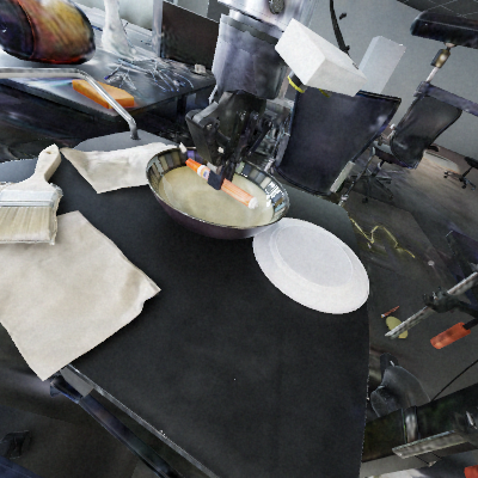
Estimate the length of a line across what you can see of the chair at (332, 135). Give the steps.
True size ≈ 41.2 cm
Opposite edges: (288, 117), (365, 149)
Apparent size = √((365 - 288)² + (149 - 117)²) = 83 px
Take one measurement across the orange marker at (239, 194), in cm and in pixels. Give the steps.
True size ≈ 5.7 cm
Opposite edges: (223, 184), (258, 206)
Apparent size = √((258 - 223)² + (206 - 184)²) = 41 px
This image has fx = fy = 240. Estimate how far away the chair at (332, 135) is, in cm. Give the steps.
Distance = focal length · true size / apparent size = 240 · 41.2 / 83 = 119.1 cm
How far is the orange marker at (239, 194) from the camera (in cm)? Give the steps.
Distance = focal length · true size / apparent size = 240 · 5.7 / 41 = 33.4 cm
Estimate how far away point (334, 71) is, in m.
0.187
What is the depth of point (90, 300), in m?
0.220
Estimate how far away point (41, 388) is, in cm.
70.2
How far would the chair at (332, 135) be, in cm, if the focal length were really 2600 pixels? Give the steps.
Distance = focal length · true size / apparent size = 2600 · 41.2 / 83 = 1290.6 cm
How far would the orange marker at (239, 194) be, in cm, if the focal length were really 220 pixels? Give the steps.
Distance = focal length · true size / apparent size = 220 · 5.7 / 41 = 30.6 cm
